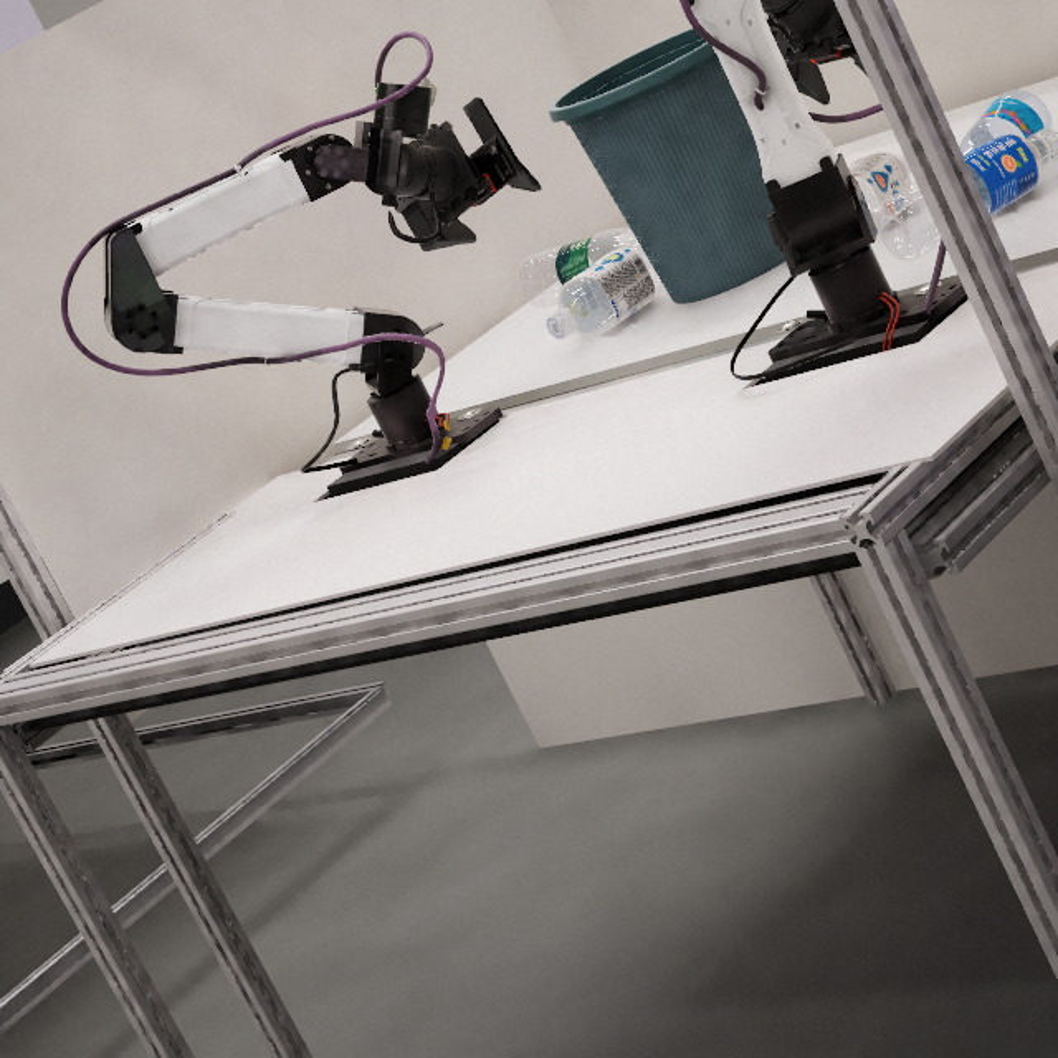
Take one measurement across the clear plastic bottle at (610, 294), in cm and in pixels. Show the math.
Real size ~ 7.0 cm
Edges: (590, 266), (626, 317)
Size in pixels = sqrt((626 - 590)**2 + (317 - 266)**2) = 62 px
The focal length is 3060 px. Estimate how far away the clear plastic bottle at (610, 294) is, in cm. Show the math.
Depth = focal length * real size / size in pixels = 3060 * 7.0 / 62 = 345.5 cm
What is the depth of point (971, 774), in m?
2.347
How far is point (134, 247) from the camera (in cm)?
308.6
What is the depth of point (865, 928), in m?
3.535
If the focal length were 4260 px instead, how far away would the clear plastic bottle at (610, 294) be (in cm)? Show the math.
Depth = focal length * real size / size in pixels = 4260 * 7.0 / 62 = 481.0 cm
